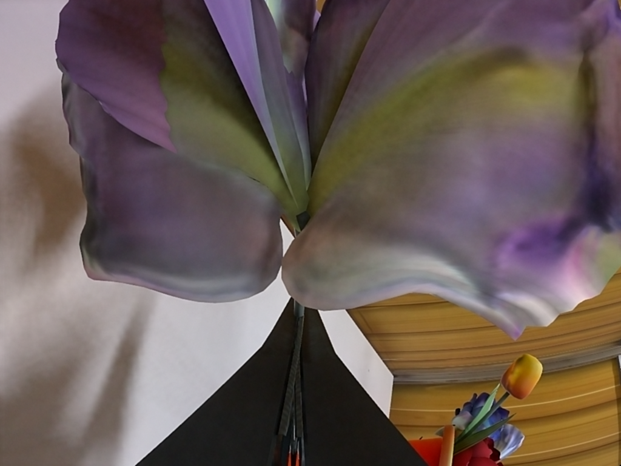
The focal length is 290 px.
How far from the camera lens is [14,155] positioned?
83 millimetres

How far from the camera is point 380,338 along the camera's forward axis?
54.7 cm

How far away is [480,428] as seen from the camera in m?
0.22

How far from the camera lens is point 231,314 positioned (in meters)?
0.21

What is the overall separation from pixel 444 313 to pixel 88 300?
0.46 metres

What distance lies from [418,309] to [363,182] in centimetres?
43.6

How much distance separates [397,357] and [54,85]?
0.74 meters

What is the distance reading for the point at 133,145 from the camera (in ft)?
0.14

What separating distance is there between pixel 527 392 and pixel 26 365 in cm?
34.3

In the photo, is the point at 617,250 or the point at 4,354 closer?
the point at 617,250

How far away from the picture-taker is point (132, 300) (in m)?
0.14

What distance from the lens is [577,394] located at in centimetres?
45.3

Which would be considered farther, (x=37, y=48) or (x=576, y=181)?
(x=37, y=48)

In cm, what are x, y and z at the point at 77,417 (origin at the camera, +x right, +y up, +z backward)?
(-11.5, -9.1, -9.2)

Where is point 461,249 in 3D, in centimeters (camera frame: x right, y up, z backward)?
(2.2, -0.2, -3.9)

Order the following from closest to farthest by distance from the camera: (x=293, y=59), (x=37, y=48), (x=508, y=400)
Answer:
1. (x=293, y=59)
2. (x=37, y=48)
3. (x=508, y=400)

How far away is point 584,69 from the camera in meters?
0.03
